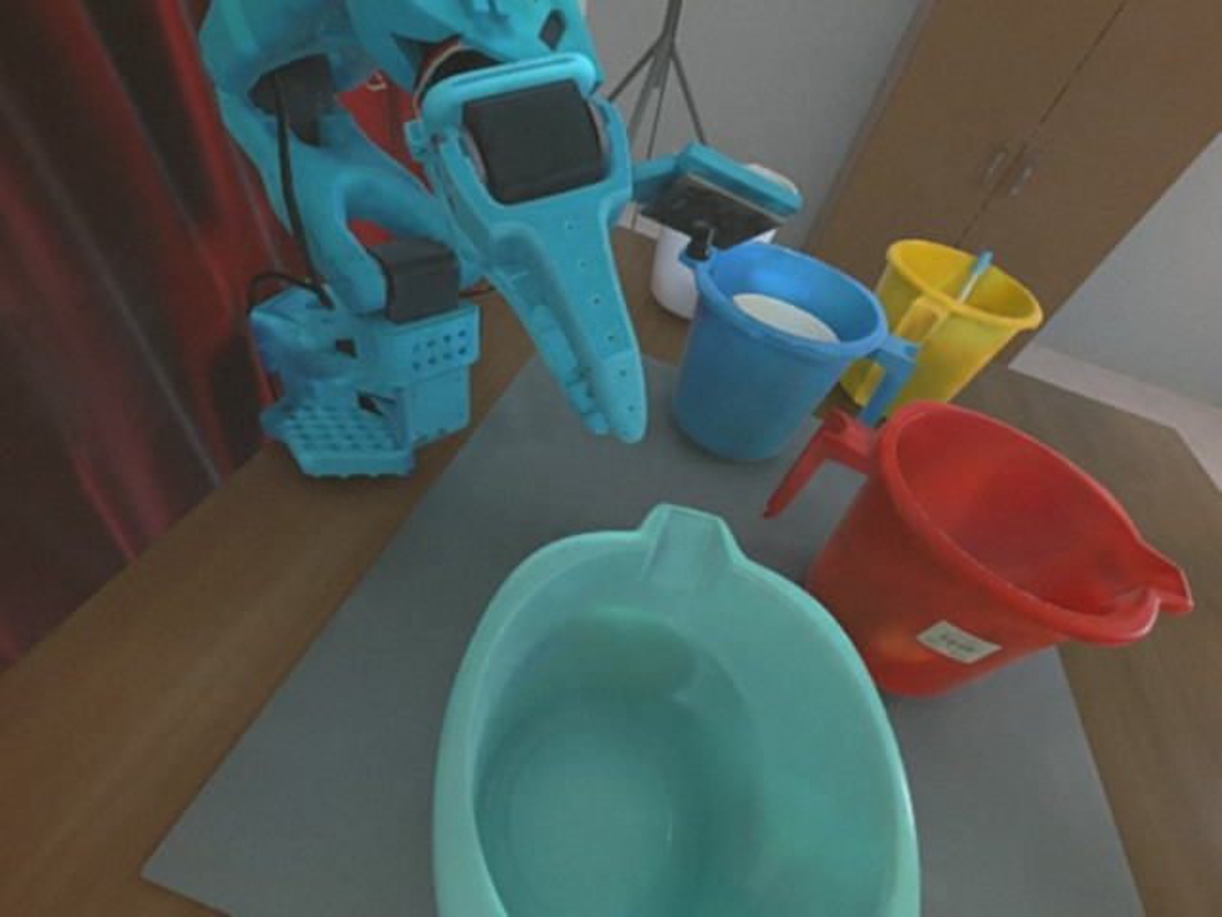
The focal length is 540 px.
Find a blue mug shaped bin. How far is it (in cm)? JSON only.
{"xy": [745, 398], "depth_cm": 34.5}
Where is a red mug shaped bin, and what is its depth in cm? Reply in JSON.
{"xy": [993, 514], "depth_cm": 30.1}
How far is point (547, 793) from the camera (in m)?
0.224
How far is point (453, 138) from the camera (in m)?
0.131
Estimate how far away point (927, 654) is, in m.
0.251
